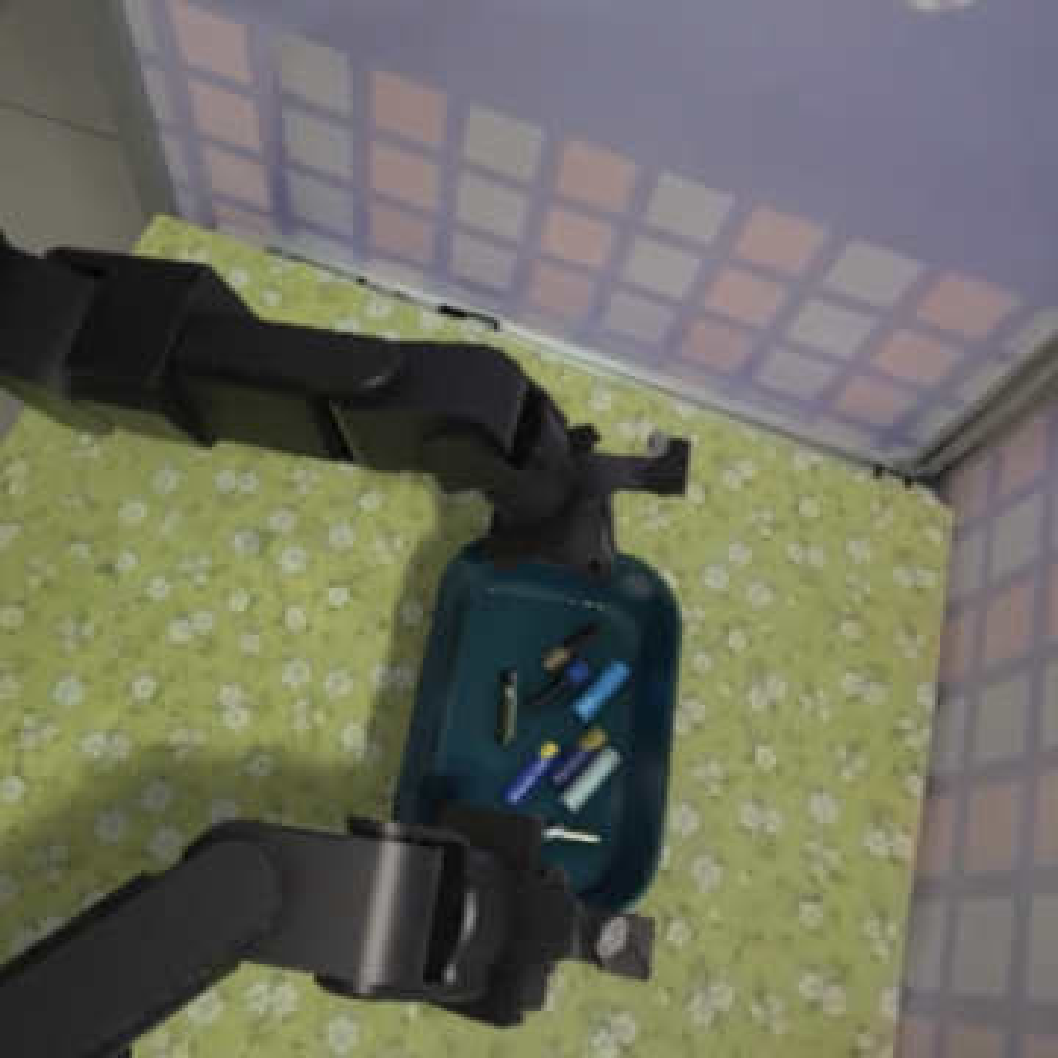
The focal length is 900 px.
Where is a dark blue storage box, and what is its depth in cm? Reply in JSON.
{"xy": [462, 645], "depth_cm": 65.3}
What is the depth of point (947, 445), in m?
0.808
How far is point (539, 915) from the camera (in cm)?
45.1
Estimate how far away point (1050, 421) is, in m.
0.706
